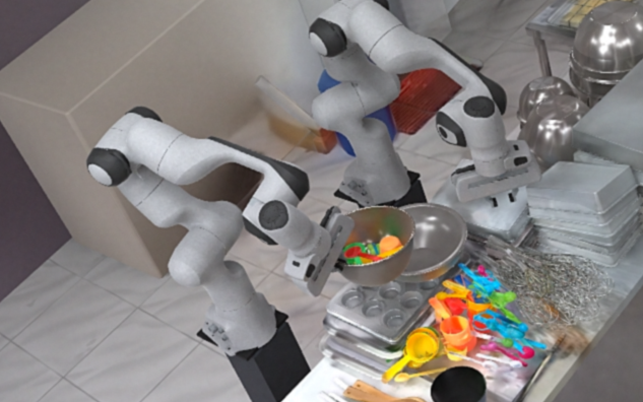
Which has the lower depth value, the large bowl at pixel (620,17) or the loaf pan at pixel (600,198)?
The loaf pan.

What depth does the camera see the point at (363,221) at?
2.63 m.

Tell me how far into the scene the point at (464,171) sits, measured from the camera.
2.48 m.

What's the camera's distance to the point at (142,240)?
4.18 m.

